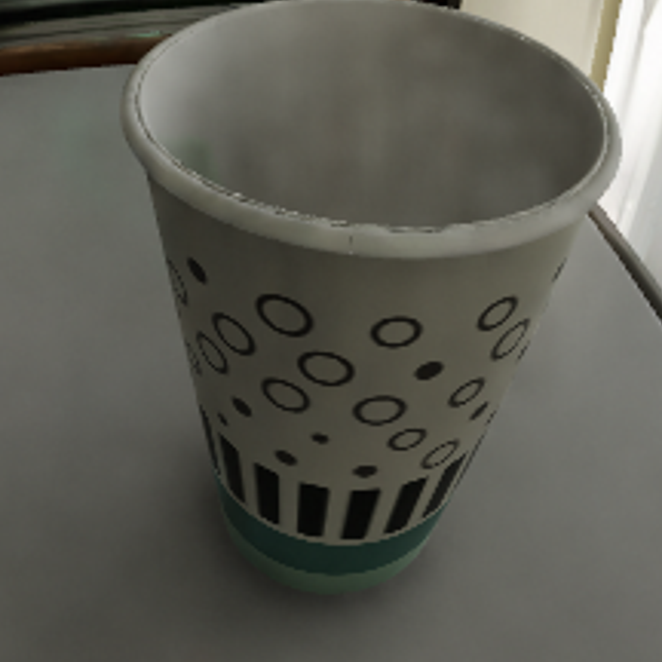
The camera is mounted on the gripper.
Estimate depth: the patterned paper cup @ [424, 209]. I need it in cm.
Roughly 17.2 cm.

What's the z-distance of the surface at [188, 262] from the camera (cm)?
Roughly 11.0 cm from the viewpoint.

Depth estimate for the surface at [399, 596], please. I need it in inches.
The depth is 7.0 in.

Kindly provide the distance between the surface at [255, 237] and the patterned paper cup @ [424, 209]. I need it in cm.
approx 8.5 cm

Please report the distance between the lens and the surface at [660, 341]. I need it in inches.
The surface at [660, 341] sits about 9.8 in away.

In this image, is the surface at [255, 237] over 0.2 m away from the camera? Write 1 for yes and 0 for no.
0

